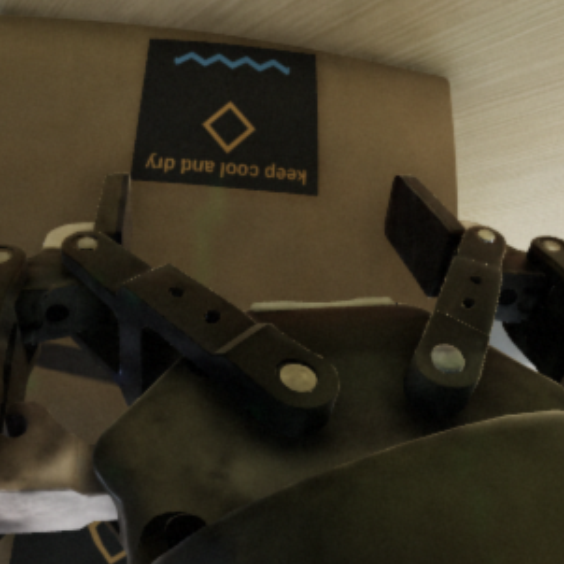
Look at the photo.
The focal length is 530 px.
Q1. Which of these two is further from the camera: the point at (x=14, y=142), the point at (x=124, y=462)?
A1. The point at (x=14, y=142)

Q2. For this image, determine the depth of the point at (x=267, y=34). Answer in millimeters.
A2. 199 millimetres

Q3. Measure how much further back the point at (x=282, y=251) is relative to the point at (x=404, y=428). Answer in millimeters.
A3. 108 millimetres

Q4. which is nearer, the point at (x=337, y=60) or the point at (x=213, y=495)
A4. The point at (x=213, y=495)

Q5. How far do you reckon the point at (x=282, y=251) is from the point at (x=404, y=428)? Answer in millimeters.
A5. 115 millimetres

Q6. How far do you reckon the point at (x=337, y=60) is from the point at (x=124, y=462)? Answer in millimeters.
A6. 185 millimetres

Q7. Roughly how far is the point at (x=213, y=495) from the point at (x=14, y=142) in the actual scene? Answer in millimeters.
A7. 164 millimetres

